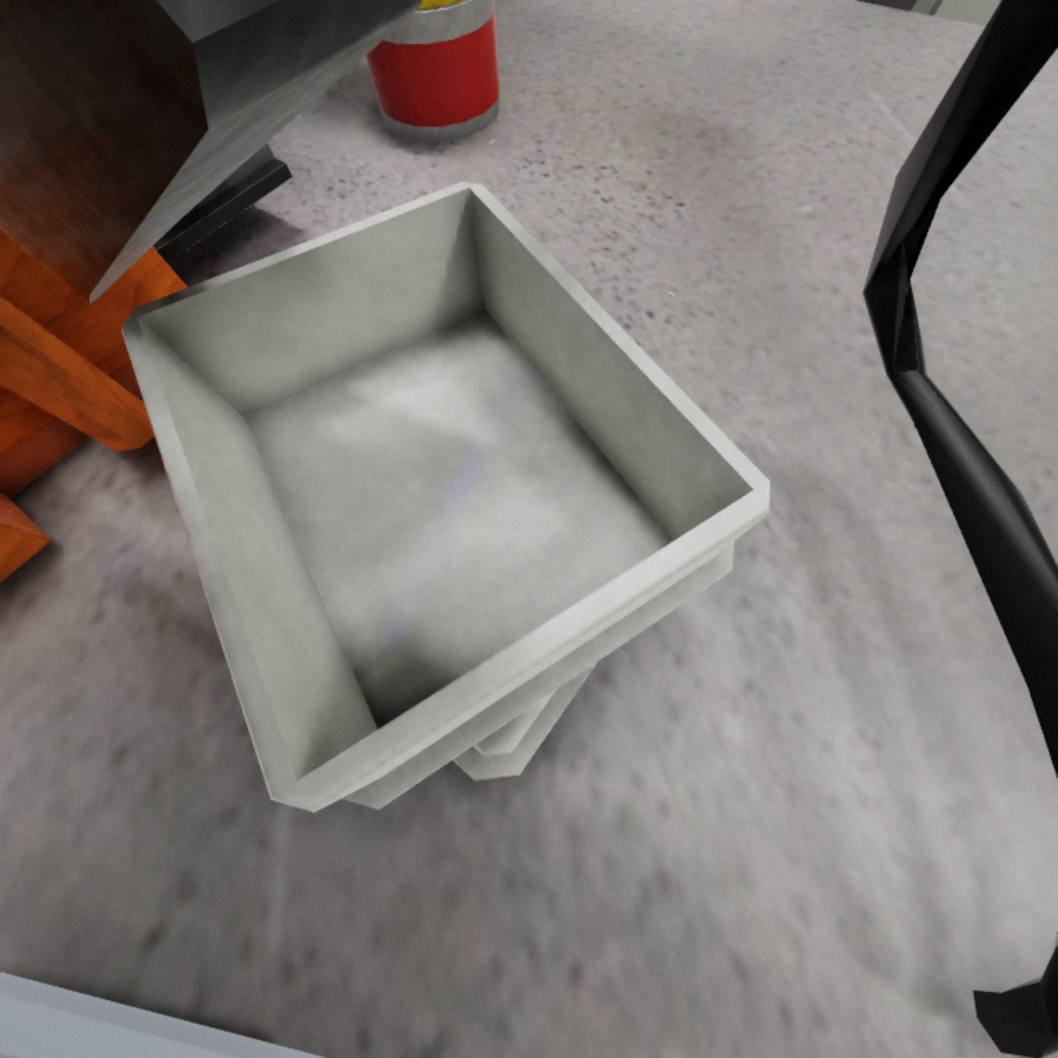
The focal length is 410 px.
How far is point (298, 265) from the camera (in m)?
0.064
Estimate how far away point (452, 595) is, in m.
0.066
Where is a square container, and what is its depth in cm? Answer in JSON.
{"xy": [327, 456], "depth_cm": 7.6}
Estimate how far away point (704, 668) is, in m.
0.088
